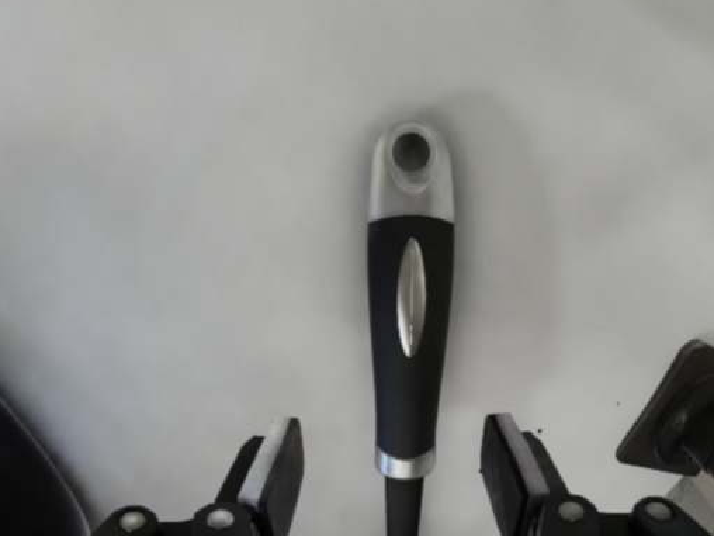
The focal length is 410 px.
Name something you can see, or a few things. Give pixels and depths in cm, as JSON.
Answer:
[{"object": "dark ladle", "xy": [416, 235], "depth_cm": 12.5}]

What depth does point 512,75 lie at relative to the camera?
0.423ft

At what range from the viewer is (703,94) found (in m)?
0.12

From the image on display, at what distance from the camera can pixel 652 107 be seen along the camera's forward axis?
125 mm

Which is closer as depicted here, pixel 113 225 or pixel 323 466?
pixel 113 225

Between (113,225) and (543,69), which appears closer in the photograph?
(543,69)

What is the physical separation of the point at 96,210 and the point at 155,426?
0.370 feet

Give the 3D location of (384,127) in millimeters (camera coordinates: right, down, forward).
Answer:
(9, -50, 139)

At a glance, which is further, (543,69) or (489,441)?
(543,69)

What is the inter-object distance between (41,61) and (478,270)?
227 mm

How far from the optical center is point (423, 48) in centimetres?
13.0

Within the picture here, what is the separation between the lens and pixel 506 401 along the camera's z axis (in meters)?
0.16

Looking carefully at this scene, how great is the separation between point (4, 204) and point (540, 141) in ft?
0.86

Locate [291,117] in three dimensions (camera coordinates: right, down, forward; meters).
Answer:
(-0.024, -0.055, 0.140)

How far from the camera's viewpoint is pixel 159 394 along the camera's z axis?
0.18 m

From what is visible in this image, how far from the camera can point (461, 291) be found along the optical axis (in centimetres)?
15.2

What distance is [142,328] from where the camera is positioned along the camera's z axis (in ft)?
0.56

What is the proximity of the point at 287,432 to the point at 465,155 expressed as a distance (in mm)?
108
